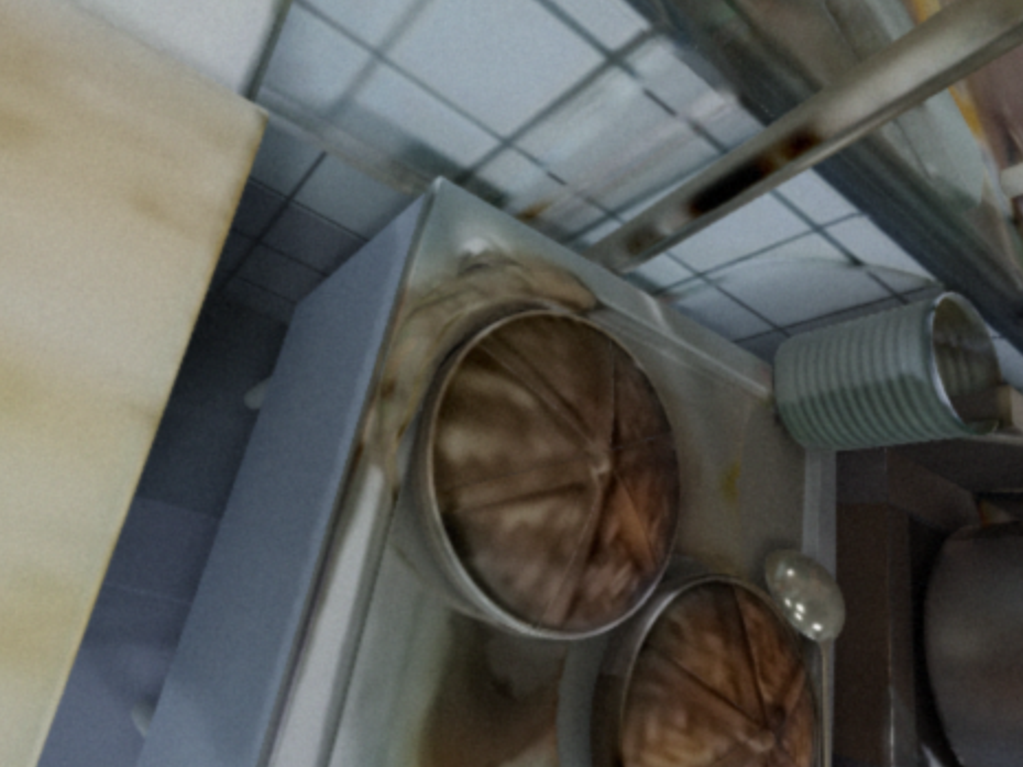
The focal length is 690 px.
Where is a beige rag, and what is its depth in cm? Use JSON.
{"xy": [568, 295], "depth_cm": 67.3}
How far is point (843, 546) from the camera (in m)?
0.845
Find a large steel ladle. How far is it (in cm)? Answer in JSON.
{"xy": [812, 609], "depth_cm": 73.8}
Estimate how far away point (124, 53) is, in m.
0.413
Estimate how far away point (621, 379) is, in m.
0.653
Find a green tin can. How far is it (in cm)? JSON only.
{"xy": [872, 368], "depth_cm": 74.1}
